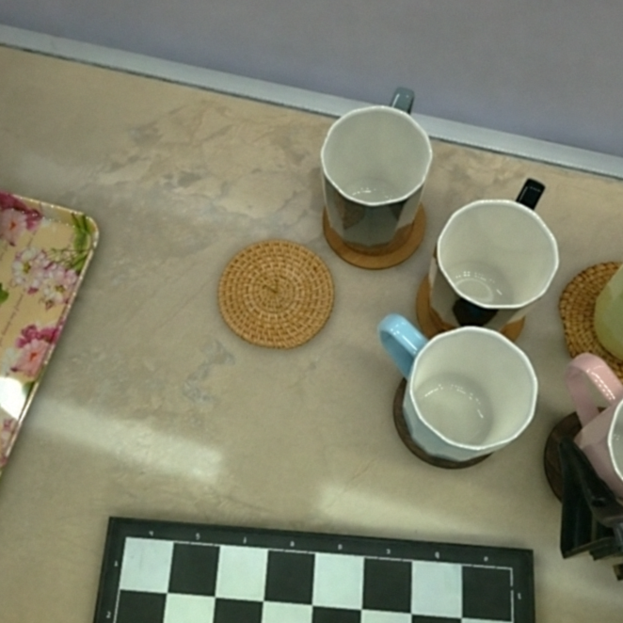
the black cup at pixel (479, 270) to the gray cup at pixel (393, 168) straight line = 11.2 cm
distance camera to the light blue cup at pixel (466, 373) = 58.4 cm
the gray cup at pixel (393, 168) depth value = 62.5 cm
